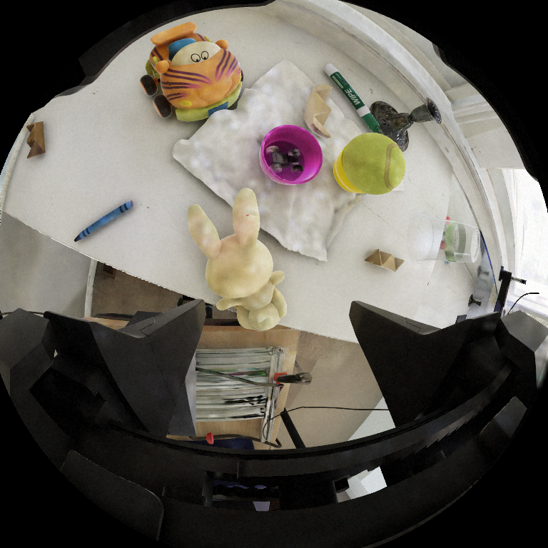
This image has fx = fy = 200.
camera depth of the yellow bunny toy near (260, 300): 0.175 m.
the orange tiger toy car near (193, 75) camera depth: 0.100 m.
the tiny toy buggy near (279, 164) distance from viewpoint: 0.165 m.
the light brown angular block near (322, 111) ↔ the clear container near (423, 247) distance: 0.245 m.
